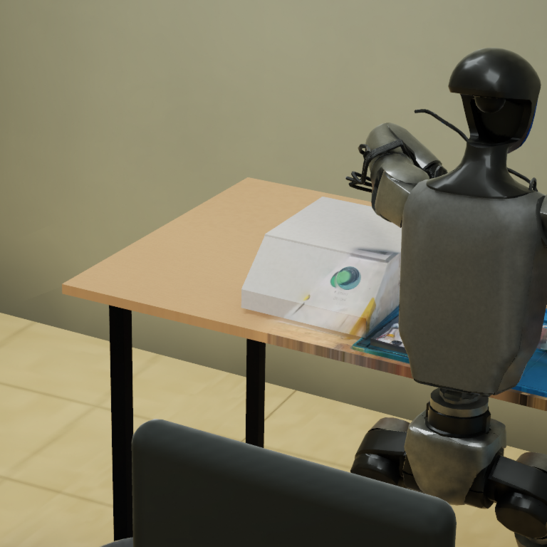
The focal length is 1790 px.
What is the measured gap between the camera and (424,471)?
260.7cm

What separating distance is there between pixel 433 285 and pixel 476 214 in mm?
122

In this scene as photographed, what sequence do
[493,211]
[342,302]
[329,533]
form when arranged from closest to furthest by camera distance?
[329,533] → [493,211] → [342,302]

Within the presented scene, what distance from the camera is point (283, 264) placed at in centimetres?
294.7

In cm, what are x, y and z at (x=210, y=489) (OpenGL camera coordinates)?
(-7.2, -24.8, -205.3)

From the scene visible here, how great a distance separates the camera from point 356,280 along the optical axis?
288.0 centimetres

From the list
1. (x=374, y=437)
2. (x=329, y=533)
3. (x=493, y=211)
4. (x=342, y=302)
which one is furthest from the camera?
(x=342, y=302)

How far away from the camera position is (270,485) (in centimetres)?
200.9

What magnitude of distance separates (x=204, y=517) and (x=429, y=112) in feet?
3.294

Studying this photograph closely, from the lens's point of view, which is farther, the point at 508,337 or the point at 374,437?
the point at 374,437

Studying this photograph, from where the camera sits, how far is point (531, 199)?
248.1 centimetres

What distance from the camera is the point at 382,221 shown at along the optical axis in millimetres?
3043

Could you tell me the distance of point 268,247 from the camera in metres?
2.972

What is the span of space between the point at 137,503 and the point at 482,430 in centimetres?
66.6

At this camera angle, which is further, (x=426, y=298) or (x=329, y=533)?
(x=426, y=298)

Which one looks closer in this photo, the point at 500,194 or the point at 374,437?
the point at 500,194

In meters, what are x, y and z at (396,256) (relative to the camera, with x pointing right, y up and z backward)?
(0.199, 0.028, -2.906)

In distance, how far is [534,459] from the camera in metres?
2.620

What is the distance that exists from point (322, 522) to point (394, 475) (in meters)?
0.693

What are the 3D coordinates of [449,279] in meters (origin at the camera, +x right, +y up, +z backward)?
(0.248, -0.009, -2.517)

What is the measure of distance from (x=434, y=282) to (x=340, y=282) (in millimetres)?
376

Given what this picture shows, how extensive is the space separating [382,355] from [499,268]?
38.7cm

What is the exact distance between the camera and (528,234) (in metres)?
2.466
